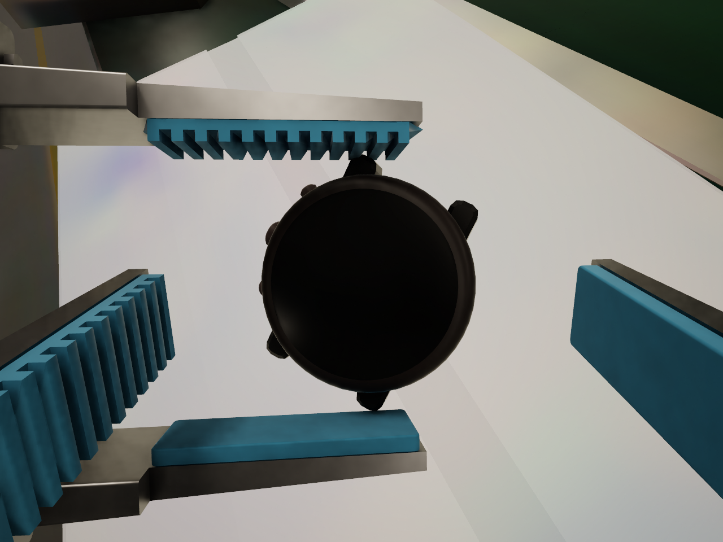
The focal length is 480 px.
What's the camera's distance to point <76, 97>? Answer: 7.7cm
Where along the depth axis is the black watch case at <385, 323>, counting from the camera? Answer: 9.5cm
Depth reading at point <18, 230>? Answer: 151.5cm
